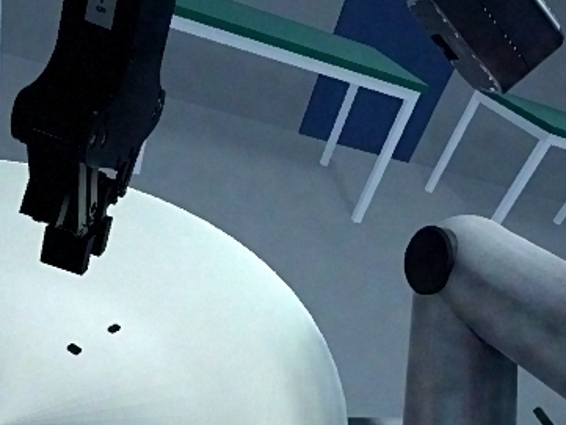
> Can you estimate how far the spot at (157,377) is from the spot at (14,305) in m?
0.092
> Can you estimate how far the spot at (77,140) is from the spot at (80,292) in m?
0.172
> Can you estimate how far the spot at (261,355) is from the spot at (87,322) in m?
0.102
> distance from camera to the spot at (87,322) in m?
0.279
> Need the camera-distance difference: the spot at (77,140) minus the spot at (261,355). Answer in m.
-0.109
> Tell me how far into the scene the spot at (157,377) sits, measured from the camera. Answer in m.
0.259
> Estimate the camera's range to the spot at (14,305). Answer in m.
0.273
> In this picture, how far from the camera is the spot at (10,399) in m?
0.212
